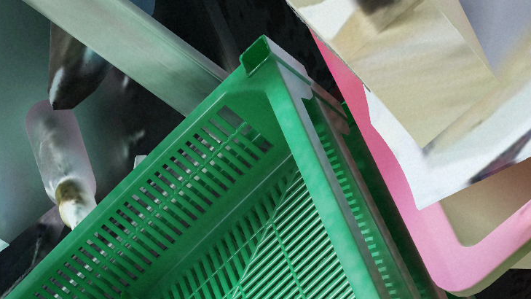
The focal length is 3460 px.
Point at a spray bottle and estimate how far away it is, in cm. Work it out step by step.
Location: (49, 128)
Endpoints: (39, 171), (87, 155)
Apparent size = sqrt((87 - 39)**2 + (171 - 155)**2) = 51 px
Real size ~ 3.2 cm
Distance = focal length * real size / apparent size = 3460 * 3.2 / 51 = 217.1 cm
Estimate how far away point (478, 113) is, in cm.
193.0
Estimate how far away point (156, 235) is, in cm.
207.0
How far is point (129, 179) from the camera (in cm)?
205.2
